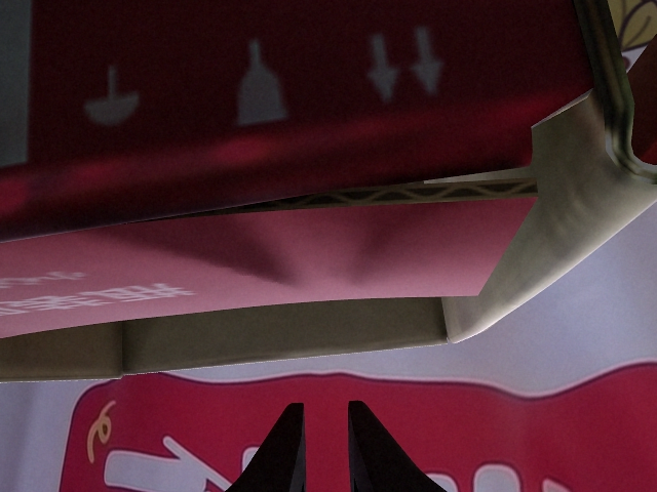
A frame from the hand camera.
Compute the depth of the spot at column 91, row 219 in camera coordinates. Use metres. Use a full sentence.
The spot at column 91, row 219 appears at a camera distance of 0.062 metres.
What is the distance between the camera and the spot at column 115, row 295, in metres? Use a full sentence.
Looking through the camera, the spot at column 115, row 295 is about 0.115 metres away.
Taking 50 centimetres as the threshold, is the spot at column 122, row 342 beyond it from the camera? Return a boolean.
False
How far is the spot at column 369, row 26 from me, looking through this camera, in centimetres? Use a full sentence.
From where the picture was taken, the spot at column 369, row 26 is about 6.0 centimetres away.
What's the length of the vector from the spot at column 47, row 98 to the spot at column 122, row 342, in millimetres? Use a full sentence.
As the crow flies, the spot at column 47, row 98 to the spot at column 122, row 342 is 325 millimetres.
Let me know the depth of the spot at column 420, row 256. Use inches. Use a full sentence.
The camera is separated from the spot at column 420, row 256 by 3.5 inches.
